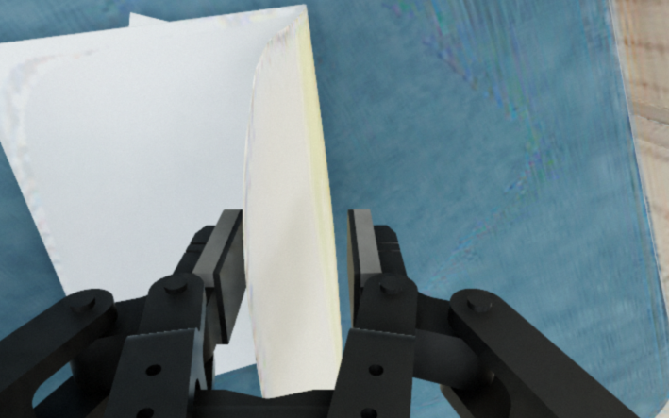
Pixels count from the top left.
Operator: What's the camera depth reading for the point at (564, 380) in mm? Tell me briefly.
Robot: Approximately 85 mm.
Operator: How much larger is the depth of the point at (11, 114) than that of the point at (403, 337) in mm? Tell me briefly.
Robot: Close to 127 mm.
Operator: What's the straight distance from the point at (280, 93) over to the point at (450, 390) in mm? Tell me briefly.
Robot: Roughly 102 mm.
